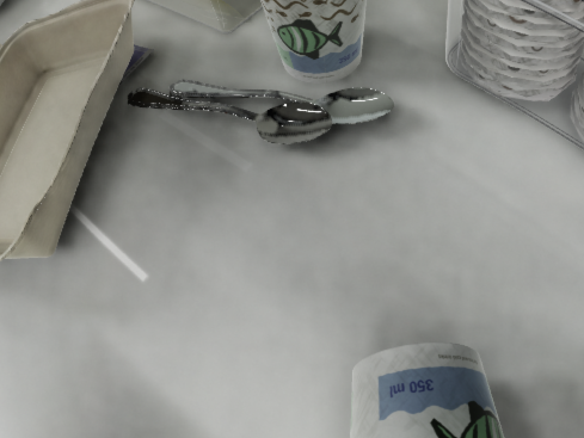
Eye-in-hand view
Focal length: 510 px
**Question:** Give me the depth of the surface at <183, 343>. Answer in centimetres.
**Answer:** about 27.7 cm

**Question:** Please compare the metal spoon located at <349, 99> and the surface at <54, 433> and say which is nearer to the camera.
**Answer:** the surface at <54, 433>

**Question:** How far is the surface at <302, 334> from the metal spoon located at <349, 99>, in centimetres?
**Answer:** about 16.4 cm

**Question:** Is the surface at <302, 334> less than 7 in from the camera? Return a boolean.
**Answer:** false

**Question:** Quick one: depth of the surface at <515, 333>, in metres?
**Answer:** about 0.252 m

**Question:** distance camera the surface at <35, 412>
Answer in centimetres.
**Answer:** about 26.7 cm

